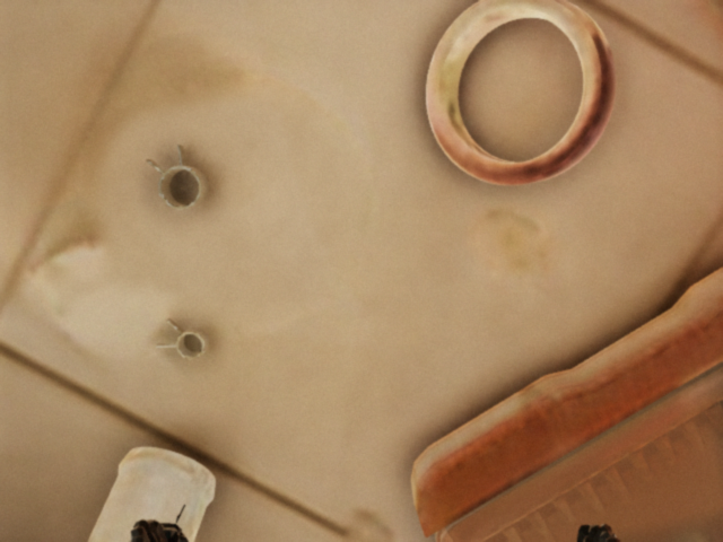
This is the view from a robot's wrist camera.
what's the real distance the surface at 461,42 to the mottled tape ring at 467,26 -> roughly 0.5 cm
Depth to the mottled tape ring at 467,26, please. -> roughly 21.2 cm
In this picture, how far from the camera is the surface at 537,262? -> roughly 24.0 cm
In three-dimensional space, how far apart are the surface at 494,173 and the surface at 537,262? -> roughly 4.2 cm
Give me the depth of the surface at 362,377. -> roughly 24.6 cm
what depth is the surface at 494,173 at -> roughly 21.5 cm
